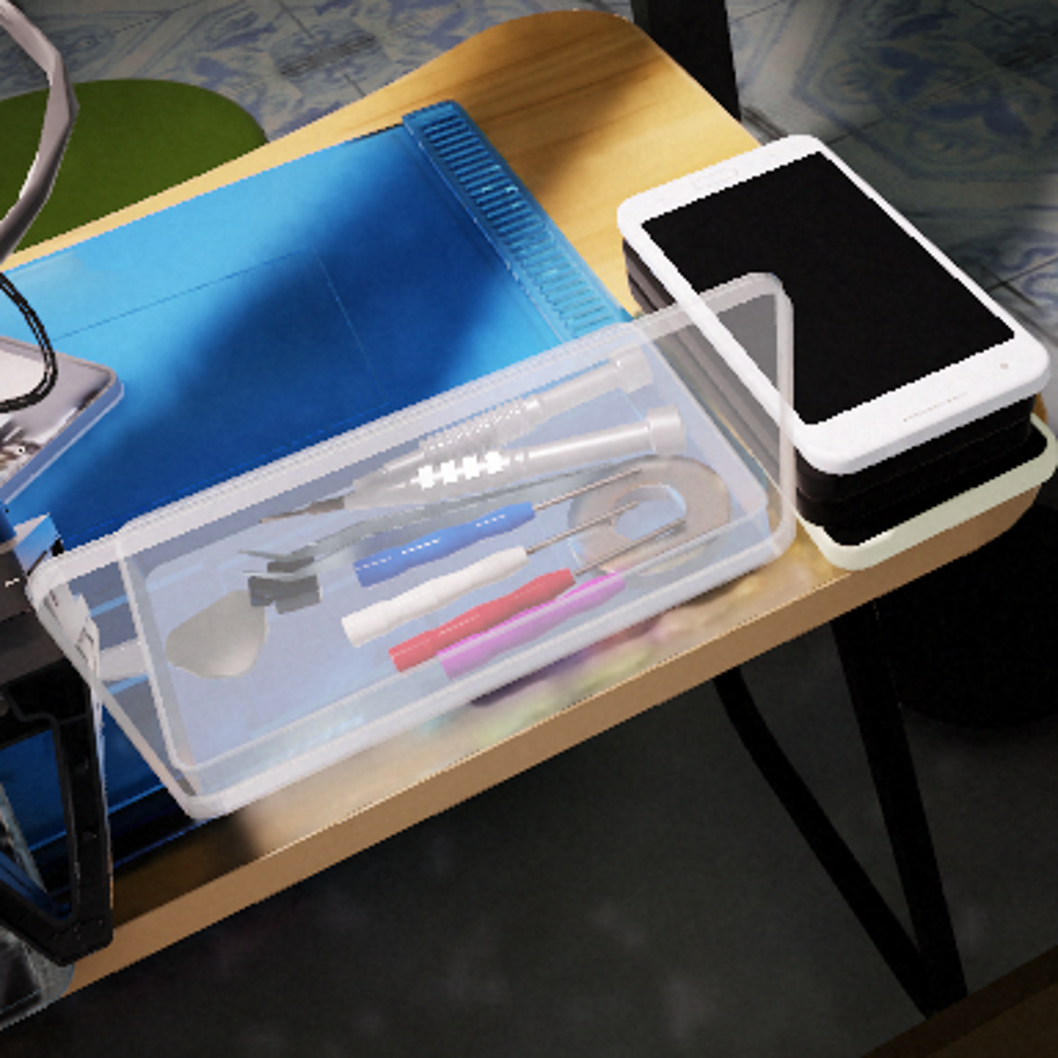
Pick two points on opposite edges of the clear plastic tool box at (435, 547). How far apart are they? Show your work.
Real size ~ 17.3 cm
Endpoints: (102, 702), (793, 382)
Size in the image = sqrt((793 - 102)**2 + (702 - 382)**2) = 761 px
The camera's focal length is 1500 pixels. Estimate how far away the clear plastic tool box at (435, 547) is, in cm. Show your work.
Depth = focal length * real size / size in the image = 1500 * 17.3 / 761 = 34.1 cm
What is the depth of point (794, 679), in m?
0.956
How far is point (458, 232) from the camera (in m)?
0.574
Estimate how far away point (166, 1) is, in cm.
192.8
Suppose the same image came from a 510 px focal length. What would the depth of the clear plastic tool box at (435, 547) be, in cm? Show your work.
Depth = focal length * real size / size in the image = 510 * 17.3 / 761 = 11.6 cm
